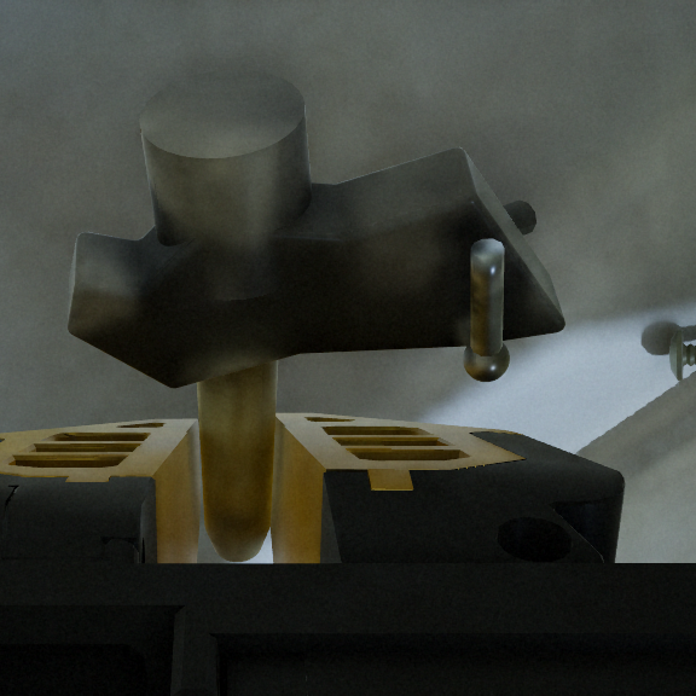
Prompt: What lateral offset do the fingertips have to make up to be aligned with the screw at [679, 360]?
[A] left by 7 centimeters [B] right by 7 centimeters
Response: [B]

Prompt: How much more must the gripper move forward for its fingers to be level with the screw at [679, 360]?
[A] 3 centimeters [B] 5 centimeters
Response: [A]

